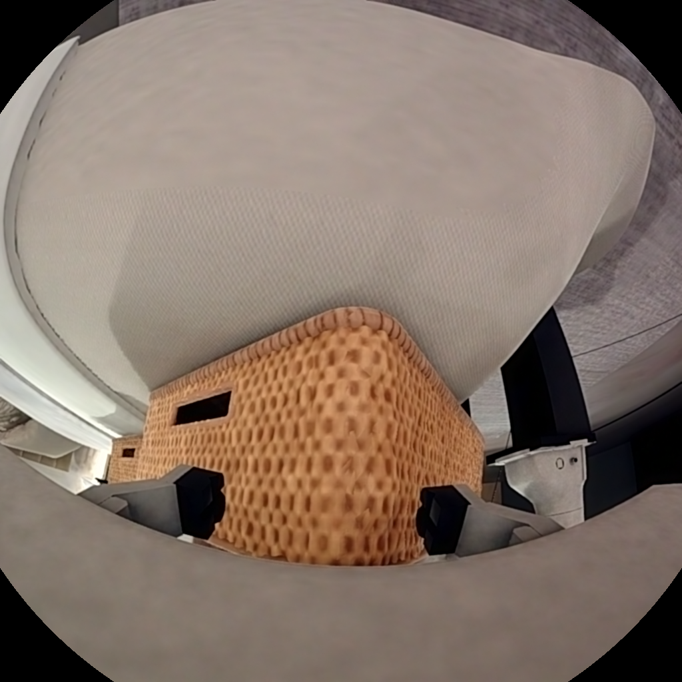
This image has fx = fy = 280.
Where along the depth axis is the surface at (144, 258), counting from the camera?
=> It's 14 centimeters away.
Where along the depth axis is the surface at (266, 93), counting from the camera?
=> It's 12 centimeters away.
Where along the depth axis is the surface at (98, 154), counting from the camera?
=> It's 11 centimeters away.
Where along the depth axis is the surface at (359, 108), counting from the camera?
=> It's 13 centimeters away.
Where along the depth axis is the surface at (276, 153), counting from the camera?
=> It's 13 centimeters away.
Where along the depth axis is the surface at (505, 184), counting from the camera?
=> It's 14 centimeters away.
